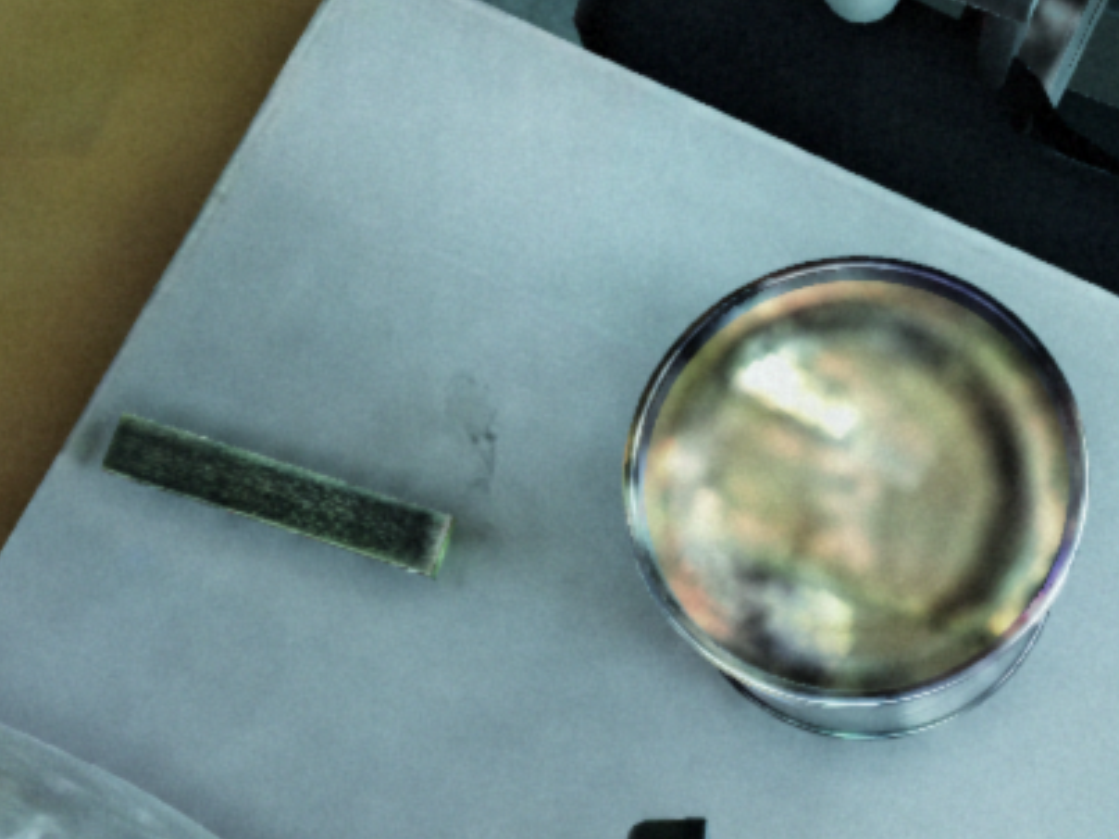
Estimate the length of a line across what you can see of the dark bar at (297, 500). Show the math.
Real span: about 5.8 cm
Endpoints: (111, 441), (446, 548)
Span in pixels = sqrt((446 - 111)^2 + (548 - 441)^2) = 352 px
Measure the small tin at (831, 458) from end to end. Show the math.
Real span: about 6.6 cm
Endpoints: (694, 321), (1028, 655)
Span in pixels = sqrt((1028 - 694)^2 + (655 - 321)^2) = 472 px
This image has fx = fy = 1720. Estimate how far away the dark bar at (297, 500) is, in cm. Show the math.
Distance from the camera = focal length * real span / span in pixels = 1720 * 5.8 / 352 = 28.3 cm
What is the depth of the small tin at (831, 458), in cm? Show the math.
Distance from the camera = focal length * real span / span in pixels = 1720 * 6.6 / 472 = 24.1 cm
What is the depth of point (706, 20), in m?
0.296
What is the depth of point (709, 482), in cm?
22.3
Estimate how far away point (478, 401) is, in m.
0.279
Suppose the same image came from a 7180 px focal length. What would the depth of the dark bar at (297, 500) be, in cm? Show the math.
Distance from the camera = focal length * real span / span in pixels = 7180 * 5.8 / 352 = 118.3 cm
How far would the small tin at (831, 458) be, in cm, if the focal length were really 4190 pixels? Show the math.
Distance from the camera = focal length * real span / span in pixels = 4190 * 6.6 / 472 = 58.6 cm
